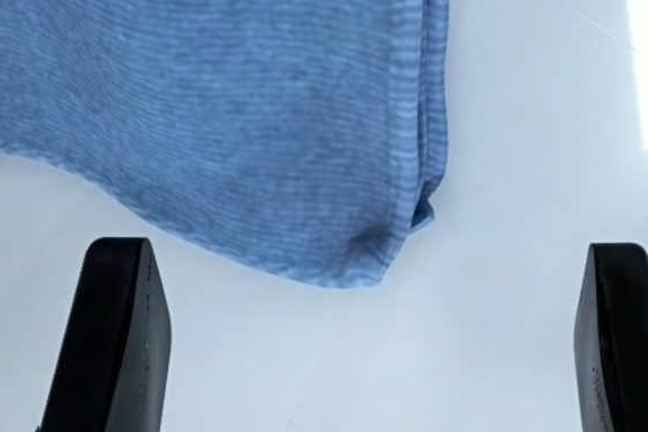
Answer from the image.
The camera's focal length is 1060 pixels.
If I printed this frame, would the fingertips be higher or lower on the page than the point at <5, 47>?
lower
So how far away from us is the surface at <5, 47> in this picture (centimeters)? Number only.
24.7
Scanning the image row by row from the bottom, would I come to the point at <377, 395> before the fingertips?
yes
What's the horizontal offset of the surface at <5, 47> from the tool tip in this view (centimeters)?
left: 8.9
